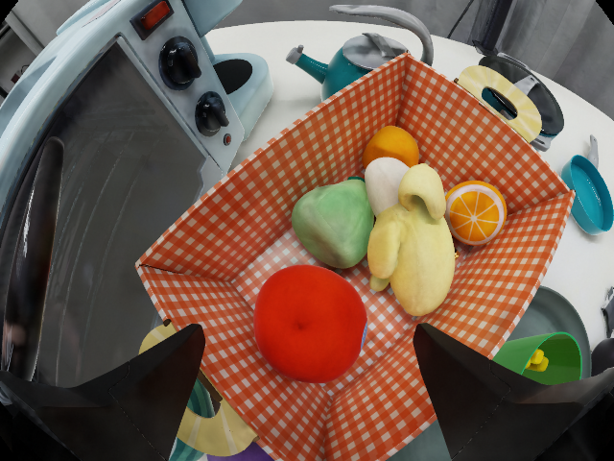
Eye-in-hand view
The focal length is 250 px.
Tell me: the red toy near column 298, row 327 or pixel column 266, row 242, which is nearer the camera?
the red toy near column 298, row 327

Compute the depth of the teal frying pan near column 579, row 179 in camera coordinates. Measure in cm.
21.0 cm

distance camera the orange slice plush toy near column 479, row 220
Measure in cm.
16.9 cm

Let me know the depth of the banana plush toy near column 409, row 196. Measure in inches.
6.0 in

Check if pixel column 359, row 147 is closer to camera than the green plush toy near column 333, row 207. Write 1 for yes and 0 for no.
0

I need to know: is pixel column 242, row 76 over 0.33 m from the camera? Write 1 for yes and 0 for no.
0

